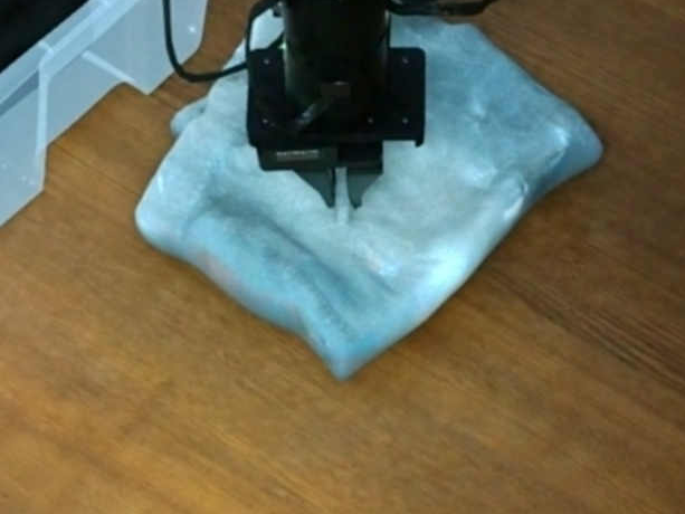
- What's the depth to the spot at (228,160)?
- 1.39 metres
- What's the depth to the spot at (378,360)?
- 1.35 metres
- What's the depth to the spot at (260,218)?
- 1.35 metres
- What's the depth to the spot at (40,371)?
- 1.33 metres
